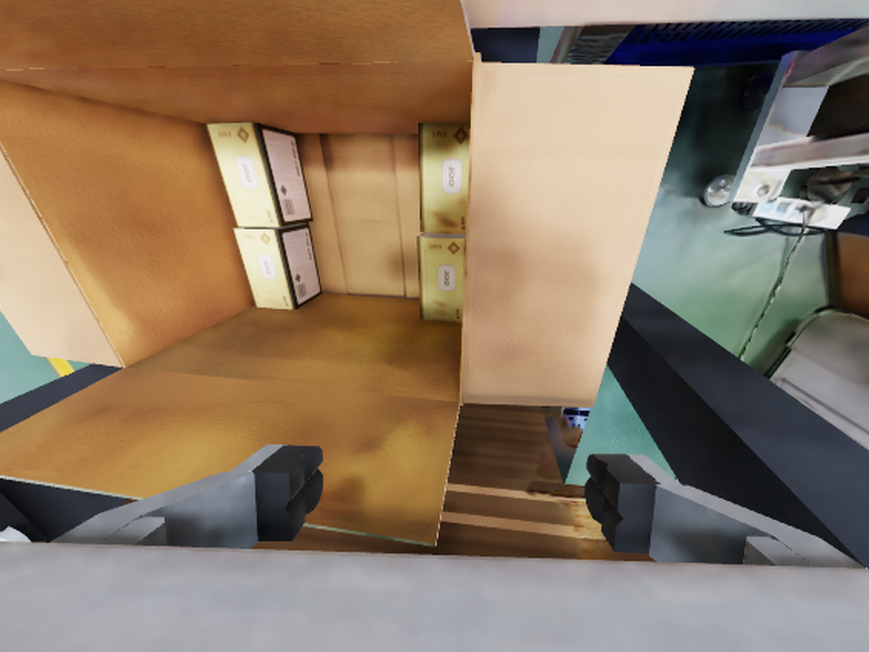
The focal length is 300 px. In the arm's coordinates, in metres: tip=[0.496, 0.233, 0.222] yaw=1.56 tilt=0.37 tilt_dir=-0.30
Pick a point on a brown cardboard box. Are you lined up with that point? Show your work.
Brown cardboard box: pixel (268, 25)
Where the gripper would land: (480, 300)
Gap right in the picture ≈ -0.095 m
Gap up in the picture ≈ 0.138 m
Picture right, in the arm's axes = (cos(yaw), sin(yaw)) = (cos(1.56), sin(1.56)) = (0.011, 1.000)
Picture up, in the arm's axes = (-sin(yaw), cos(yaw)) = (-1.000, 0.011)
Move = gap right · picture right + gap up · picture up = -0.095 · (0.011, 1.000) + 0.138 · (-1.000, 0.011) = (-0.139, -0.093) m
Target = tip + move = (0.496, 0.233) + (-0.139, -0.093) = (0.357, 0.140) m
Length of the move = √((-0.139)² + (-0.093)²) = 0.167 m
Lined up (within 0.02 m)? 0.167 ≥ 0.02, so no
